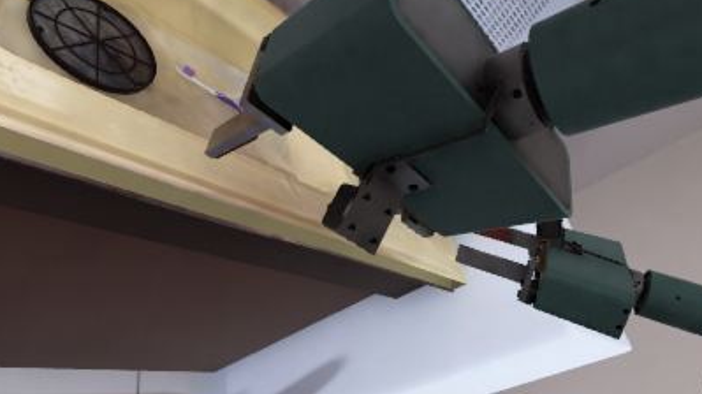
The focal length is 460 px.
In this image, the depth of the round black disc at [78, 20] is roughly 0.660 meters.
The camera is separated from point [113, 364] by 1.183 meters.
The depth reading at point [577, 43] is 0.156 meters.
